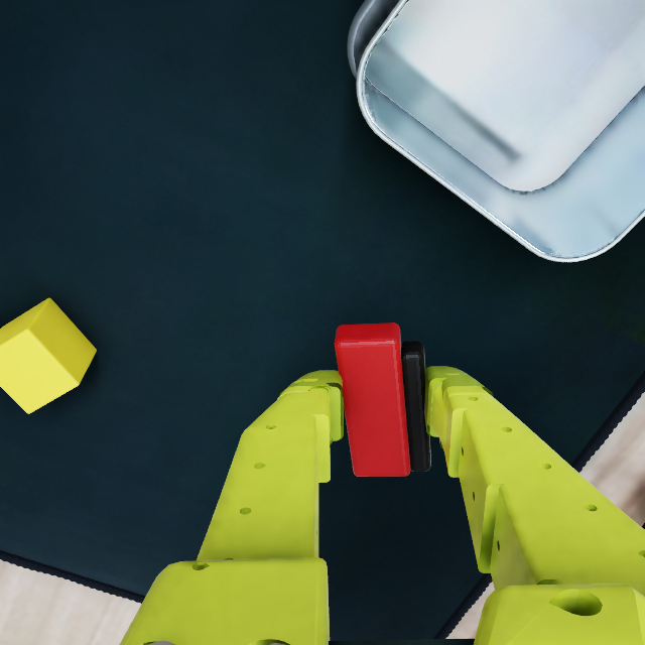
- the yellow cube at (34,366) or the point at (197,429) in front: the yellow cube at (34,366)
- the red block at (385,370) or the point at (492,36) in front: the red block at (385,370)
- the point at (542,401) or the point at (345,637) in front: the point at (542,401)
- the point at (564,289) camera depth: 20.1 cm
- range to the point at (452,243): 19.5 cm
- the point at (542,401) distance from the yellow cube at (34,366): 13.9 cm
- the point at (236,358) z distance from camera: 21.2 cm
